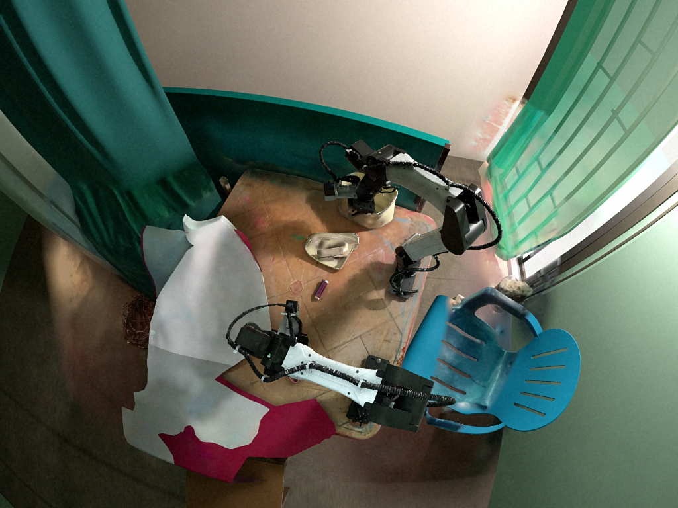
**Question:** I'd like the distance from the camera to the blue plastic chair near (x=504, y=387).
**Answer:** roughly 988mm

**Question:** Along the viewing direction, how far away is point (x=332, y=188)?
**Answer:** roughly 776mm

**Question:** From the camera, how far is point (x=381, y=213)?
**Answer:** roughly 913mm

